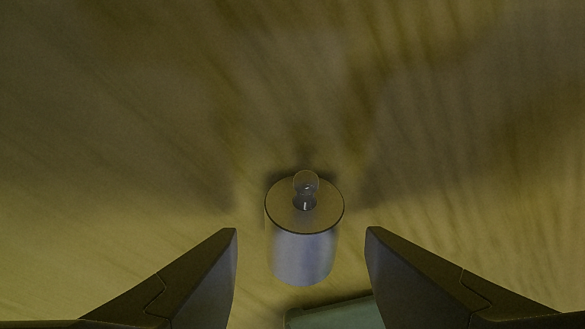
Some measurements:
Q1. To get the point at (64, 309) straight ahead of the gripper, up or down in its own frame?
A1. down

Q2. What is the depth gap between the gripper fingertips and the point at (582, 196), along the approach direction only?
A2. about 0.5 inches

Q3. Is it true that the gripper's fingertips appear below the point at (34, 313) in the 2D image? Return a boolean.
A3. false

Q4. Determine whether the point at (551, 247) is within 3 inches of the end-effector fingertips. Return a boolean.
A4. false

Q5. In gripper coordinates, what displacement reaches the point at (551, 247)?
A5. right 4.0 inches, down 0.7 inches and forward 1.0 inches

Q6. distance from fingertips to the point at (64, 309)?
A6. about 5.0 inches

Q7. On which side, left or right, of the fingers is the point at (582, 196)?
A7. right

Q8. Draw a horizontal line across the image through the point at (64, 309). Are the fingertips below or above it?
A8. above

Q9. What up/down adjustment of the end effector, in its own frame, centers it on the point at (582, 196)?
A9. up 0.3 inches

